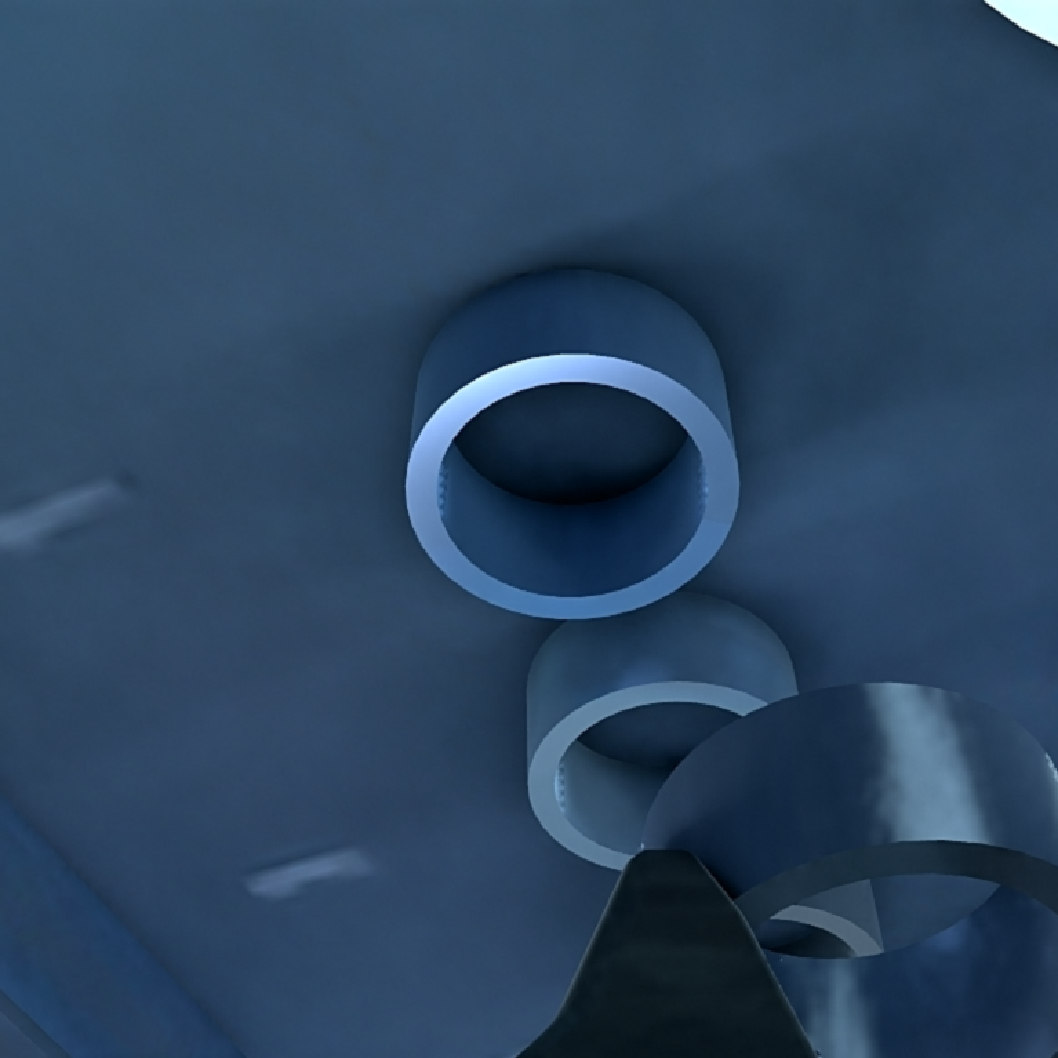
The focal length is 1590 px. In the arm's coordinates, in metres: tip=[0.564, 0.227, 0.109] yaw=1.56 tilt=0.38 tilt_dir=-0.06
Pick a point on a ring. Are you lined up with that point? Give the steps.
Ring: pixel (626, 538)
Where the gripper would land: (762, 423)
Offset right in the picture ≈ -0.010 m
Offset up in the picture ≈ -0.006 m
Picture right, in the arm's axes = (cos(yaw), sin(yaw)) = (cos(1.56), sin(1.56)) = (0.011, 1.000)
Picture up, in the arm's axes = (-sin(yaw), cos(yaw)) = (-1.000, 0.011)
Move = offset right × picture right + offset up × picture up = -0.010 × (0.011, 1.000) + (-0.006) × (-1.000, 0.011) = (0.006, -0.010) m
New position = tip + move = (0.564, 0.227) + (0.006, -0.010) = (0.570, 0.217) m
Distance to move = √(0.006² + (-0.010)²) = 0.012 m
Lined up (within 0.02 m)? 0.012 < 0.02, so yes
